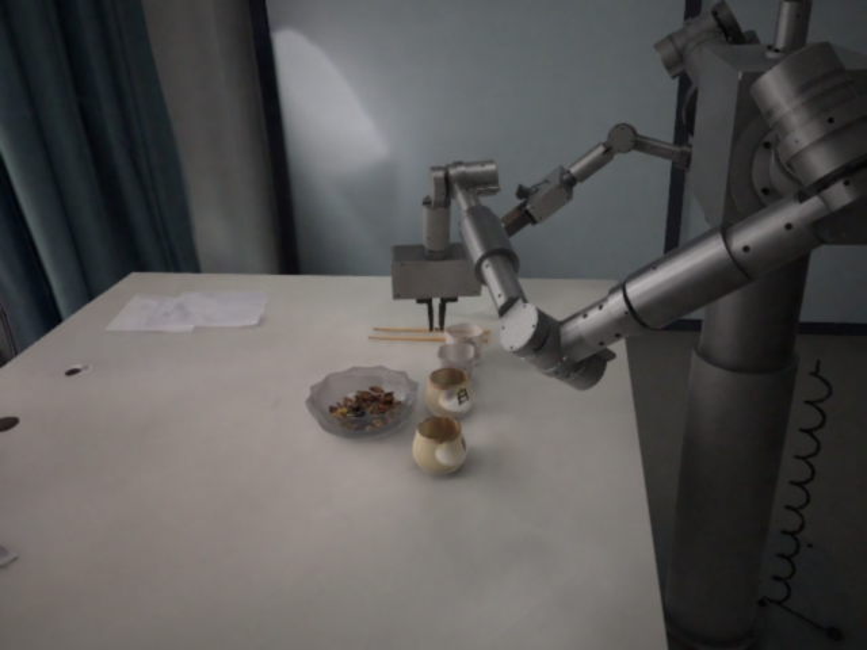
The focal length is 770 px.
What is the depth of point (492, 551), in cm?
98.1
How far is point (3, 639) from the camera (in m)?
0.89
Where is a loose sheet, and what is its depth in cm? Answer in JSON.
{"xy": [222, 314], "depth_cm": 169.3}
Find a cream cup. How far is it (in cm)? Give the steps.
Location: (440, 447)
Edge pixels: (440, 416), (440, 473)
Size in pixels = 473 - 416 = 57 px
Physical size ~ 8.9 cm
Depth = focal length * physical size / size in pixels = 770 * 8.9 / 57 = 120.2 cm
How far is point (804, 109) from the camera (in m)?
0.67
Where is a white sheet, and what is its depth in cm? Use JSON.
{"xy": [149, 316], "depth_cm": 170.3}
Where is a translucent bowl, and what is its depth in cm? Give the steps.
Location: (404, 390)
Edge pixels: (307, 406), (416, 400)
Size in pixels = sqrt((416 - 307)**2 + (406 - 400)**2) = 109 px
Physical size ~ 17.5 cm
Depth = focal length * physical size / size in pixels = 770 * 17.5 / 109 = 123.6 cm
